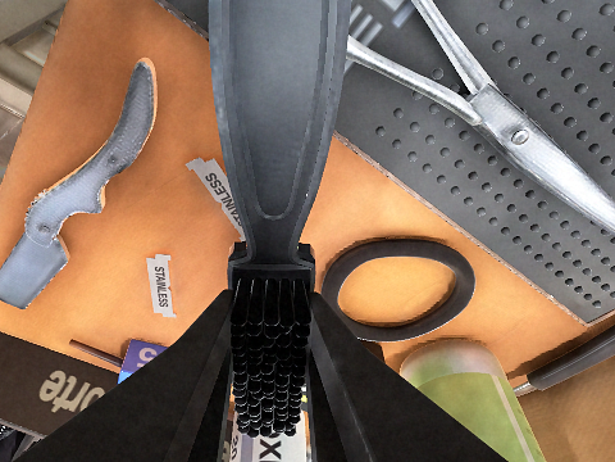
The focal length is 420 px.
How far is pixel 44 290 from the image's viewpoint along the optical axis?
19.4 centimetres

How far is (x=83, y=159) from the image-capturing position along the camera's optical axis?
0.495ft

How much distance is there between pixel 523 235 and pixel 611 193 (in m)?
0.033

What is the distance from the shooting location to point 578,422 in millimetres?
234

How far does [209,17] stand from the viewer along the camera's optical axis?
68 millimetres

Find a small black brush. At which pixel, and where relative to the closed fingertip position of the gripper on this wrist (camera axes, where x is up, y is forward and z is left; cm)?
[269, 145], offset (3.8, -3.1, -0.3)

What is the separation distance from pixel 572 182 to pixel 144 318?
0.639ft

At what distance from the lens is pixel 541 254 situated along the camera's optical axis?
0.187 metres

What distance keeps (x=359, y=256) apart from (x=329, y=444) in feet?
0.313

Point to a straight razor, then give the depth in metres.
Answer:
(135, 126), 0.137 metres

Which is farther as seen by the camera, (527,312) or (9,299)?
(527,312)

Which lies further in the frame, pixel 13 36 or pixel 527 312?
pixel 13 36

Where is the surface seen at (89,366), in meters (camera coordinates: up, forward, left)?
(-0.079, 0.235, 0.128)

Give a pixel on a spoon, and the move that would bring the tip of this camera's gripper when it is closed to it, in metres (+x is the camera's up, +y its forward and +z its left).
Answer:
[593,350], offset (-0.039, 0.109, -0.152)

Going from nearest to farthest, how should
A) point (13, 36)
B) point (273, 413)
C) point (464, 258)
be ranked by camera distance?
point (273, 413)
point (464, 258)
point (13, 36)

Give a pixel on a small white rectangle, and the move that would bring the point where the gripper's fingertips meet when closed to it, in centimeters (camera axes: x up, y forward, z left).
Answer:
(163, 304), offset (-1.5, 8.6, 6.1)

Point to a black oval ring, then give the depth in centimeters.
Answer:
[455, 304], 20.1 centimeters

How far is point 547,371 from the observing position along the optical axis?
9.17 inches

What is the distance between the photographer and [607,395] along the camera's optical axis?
0.230 metres

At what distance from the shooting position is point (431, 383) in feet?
0.694

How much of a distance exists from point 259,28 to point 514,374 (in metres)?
0.251

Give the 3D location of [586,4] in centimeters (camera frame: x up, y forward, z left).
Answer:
(6.4, 12.6, -7.8)

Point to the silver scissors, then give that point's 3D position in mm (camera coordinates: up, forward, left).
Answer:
(493, 112), at (37, 135, -57)
